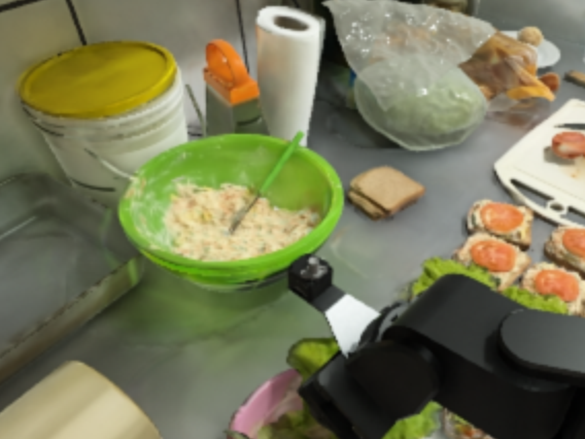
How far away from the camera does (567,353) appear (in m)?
0.240

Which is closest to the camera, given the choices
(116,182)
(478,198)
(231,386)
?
(231,386)

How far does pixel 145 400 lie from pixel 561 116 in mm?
895

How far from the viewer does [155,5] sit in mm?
910

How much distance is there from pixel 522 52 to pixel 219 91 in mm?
616

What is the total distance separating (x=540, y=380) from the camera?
242mm

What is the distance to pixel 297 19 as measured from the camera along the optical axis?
2.664ft

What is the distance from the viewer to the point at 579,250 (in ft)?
2.242

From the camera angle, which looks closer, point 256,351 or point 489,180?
point 256,351

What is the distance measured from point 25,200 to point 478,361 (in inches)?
29.45

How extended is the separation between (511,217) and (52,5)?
68.2cm

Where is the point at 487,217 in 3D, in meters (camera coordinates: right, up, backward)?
(0.298, 0.003, -0.757)

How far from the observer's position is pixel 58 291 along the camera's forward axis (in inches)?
29.02

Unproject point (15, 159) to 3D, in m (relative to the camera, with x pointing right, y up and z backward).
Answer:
(-0.365, 0.072, -0.834)

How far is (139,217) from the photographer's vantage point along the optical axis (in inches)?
28.20

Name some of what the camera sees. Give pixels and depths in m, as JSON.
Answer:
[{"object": "white bucket", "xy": [149, 128], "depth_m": 0.736}]

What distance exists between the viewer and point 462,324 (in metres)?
0.280

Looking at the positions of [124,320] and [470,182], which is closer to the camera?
[124,320]
